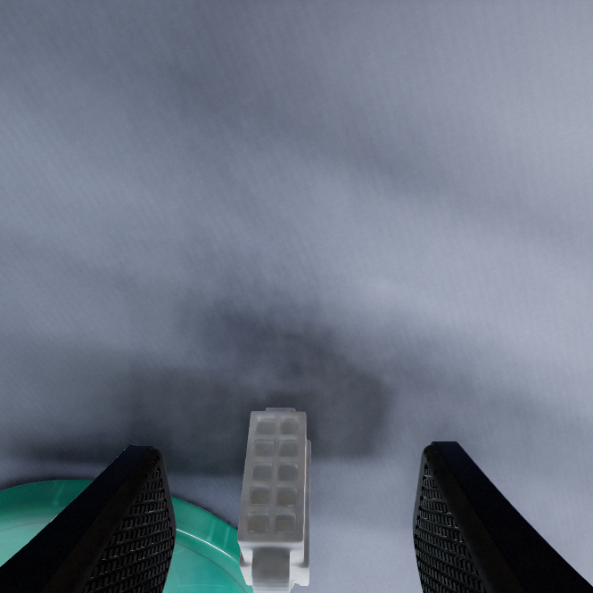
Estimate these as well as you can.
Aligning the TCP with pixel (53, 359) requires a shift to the left.
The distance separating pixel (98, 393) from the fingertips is 43 mm.
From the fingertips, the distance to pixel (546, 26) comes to 78 mm.
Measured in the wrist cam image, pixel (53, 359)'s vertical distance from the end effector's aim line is 17 mm up.
